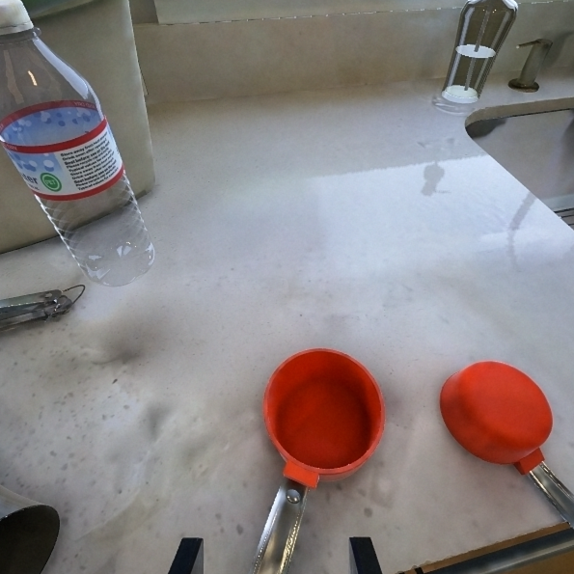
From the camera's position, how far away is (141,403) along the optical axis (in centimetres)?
25.4

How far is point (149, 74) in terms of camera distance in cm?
53.3

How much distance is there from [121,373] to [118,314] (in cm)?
5.7

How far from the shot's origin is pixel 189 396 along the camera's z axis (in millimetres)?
257

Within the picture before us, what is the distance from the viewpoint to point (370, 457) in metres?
0.230

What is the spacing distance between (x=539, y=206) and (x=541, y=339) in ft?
0.614

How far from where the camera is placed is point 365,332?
0.290 metres

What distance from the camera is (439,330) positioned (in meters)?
0.291

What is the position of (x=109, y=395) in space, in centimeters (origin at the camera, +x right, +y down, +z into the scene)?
(-12.7, 7.7, 25.9)

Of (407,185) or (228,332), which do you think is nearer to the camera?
(228,332)

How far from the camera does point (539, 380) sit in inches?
10.33

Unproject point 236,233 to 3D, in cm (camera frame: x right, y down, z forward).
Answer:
(-5.2, -5.6, 36.7)

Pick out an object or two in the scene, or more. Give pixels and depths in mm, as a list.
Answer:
- red measuring cup (306, 402): 249 mm
- plastic water bottle (83, 165): 231 mm
- soap dispenser (485, 10): 466 mm

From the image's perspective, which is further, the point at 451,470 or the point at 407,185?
the point at 407,185

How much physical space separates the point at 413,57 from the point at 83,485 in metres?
0.720

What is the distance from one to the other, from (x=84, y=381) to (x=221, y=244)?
0.548 ft

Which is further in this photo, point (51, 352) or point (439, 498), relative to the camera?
point (51, 352)

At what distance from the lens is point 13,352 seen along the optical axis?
28.1cm
